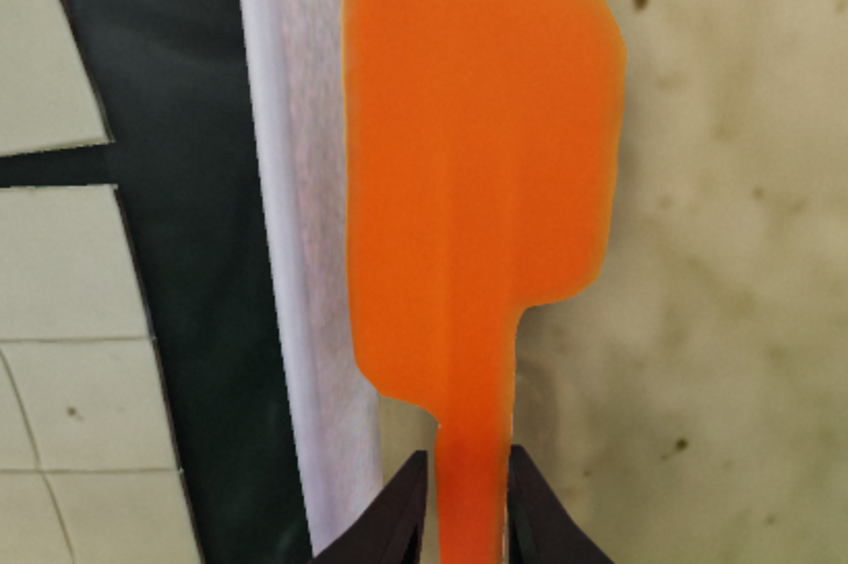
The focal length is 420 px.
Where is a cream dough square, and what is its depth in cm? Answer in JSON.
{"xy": [118, 542], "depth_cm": 17.0}
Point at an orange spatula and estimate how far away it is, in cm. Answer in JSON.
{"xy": [536, 83], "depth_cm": 7.7}
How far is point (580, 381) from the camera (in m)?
0.14
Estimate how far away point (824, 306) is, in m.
0.13
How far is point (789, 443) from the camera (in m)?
0.14
